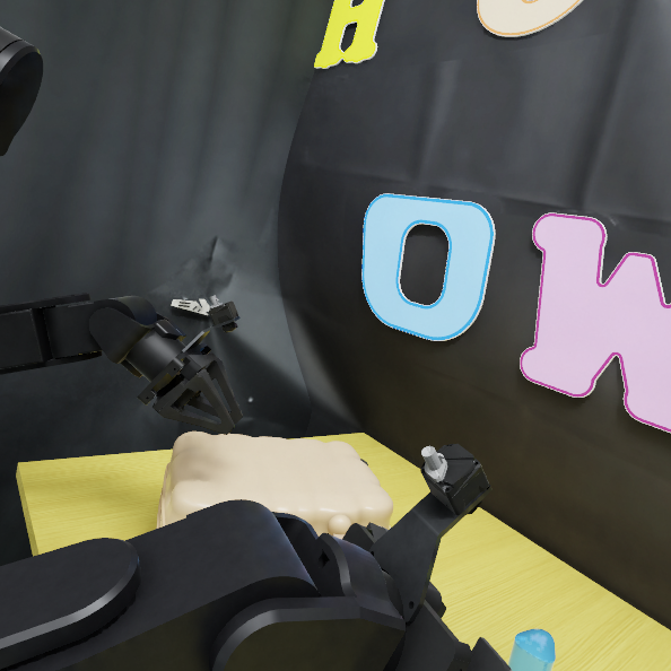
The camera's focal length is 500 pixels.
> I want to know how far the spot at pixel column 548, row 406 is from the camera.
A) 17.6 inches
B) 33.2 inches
B
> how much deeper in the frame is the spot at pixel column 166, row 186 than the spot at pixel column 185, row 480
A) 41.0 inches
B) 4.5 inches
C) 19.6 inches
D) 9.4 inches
C
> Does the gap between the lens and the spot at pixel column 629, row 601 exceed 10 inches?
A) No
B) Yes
B
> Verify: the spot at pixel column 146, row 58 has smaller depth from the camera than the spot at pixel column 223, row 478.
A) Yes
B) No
B
